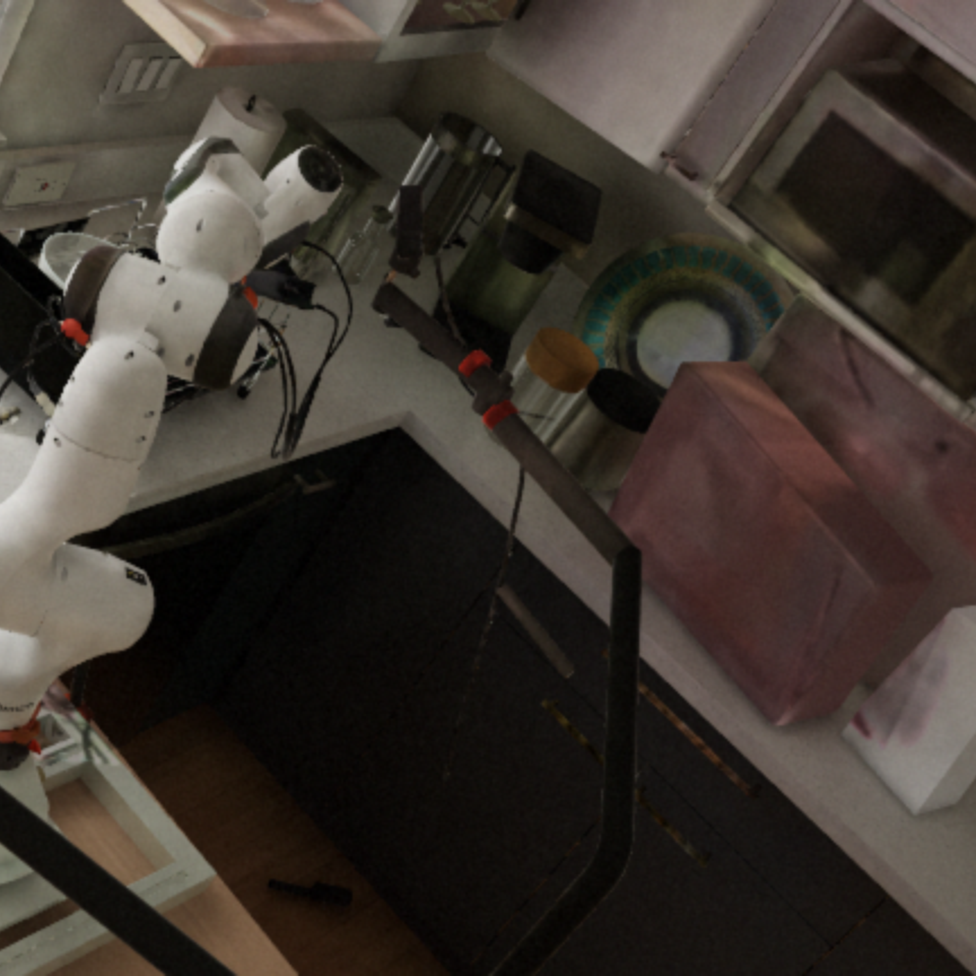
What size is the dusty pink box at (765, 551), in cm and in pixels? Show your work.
Actual size ~ 51.8 cm
Edge pixels: (652, 422), (869, 668)
Apparent size = sqrt((869 - 652)**2 + (668 - 422)**2) = 328 px
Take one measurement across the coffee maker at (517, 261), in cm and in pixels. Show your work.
Actual size ~ 16.6 cm
Edge pixels: (474, 233), (550, 282)
Apparent size = sqrt((550 - 474)**2 + (282 - 233)**2) = 90 px
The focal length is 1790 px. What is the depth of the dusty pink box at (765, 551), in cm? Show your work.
Distance from the camera = focal length * actual size / apparent size = 1790 * 51.8 / 328 = 282.7 cm
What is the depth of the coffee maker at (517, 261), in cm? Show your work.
Distance from the camera = focal length * actual size / apparent size = 1790 * 16.6 / 90 = 330.2 cm
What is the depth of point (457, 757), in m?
3.21
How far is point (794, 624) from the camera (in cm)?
278.2
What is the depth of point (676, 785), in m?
2.93
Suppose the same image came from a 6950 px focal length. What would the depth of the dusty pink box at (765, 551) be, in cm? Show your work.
Distance from the camera = focal length * actual size / apparent size = 6950 * 51.8 / 328 = 1097.6 cm
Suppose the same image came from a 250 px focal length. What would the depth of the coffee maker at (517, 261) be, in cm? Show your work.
Distance from the camera = focal length * actual size / apparent size = 250 * 16.6 / 90 = 46.1 cm
